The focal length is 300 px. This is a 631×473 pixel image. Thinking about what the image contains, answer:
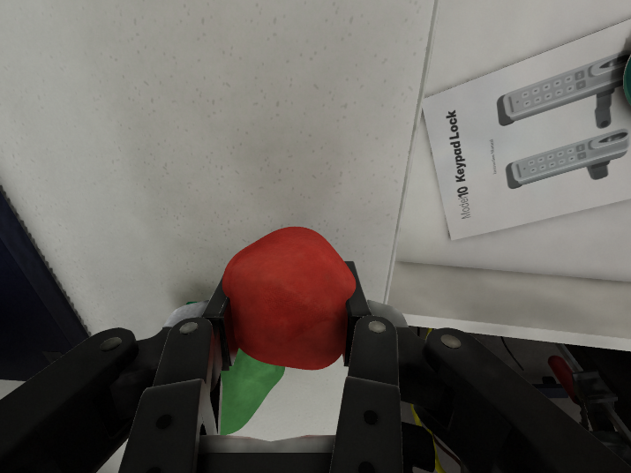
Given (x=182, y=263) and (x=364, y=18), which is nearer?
(x=364, y=18)

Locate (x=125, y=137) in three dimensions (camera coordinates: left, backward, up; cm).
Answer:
(10.1, -15.7, 5.3)

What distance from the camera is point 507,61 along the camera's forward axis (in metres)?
0.250

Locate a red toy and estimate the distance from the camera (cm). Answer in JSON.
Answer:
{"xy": [266, 293], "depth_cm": 8.9}

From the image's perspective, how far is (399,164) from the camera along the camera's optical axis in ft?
0.475

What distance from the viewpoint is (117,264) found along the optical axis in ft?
0.655

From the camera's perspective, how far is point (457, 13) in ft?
0.788

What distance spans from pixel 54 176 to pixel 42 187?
1.4cm

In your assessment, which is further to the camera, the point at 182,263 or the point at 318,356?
the point at 182,263

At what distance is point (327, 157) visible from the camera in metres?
0.148

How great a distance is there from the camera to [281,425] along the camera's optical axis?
0.861ft

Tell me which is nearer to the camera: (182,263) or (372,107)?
(372,107)

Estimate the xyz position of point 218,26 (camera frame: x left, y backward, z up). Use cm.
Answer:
(4.2, -12.8, 9.1)

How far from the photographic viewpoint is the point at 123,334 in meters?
0.080

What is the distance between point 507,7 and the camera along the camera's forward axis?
234mm

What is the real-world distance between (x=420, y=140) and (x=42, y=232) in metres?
0.312

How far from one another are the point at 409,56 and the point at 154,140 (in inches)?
5.15

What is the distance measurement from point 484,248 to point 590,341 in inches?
4.65
